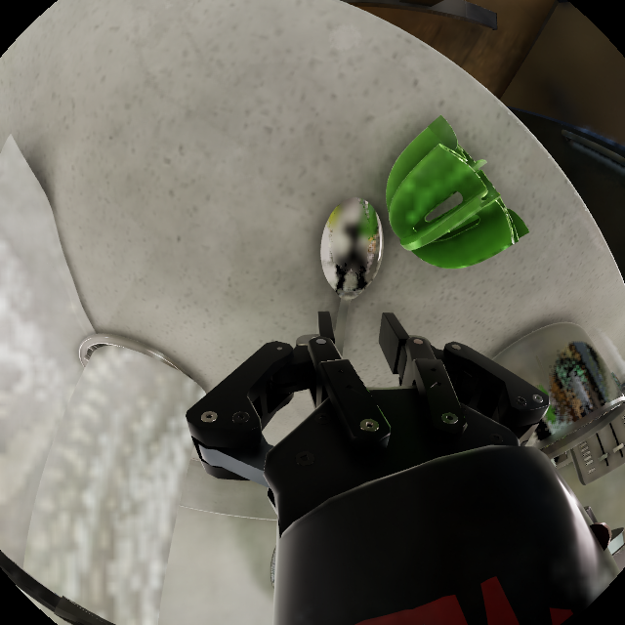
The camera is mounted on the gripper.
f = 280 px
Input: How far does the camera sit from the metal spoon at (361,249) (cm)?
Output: 13.3
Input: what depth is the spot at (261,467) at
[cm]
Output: 7.0
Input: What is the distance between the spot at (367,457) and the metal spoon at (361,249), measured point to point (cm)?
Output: 9.7
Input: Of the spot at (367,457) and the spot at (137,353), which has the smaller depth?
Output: spot at (367,457)
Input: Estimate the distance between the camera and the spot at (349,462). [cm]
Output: 6.6
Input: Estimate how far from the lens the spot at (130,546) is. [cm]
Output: 10.9
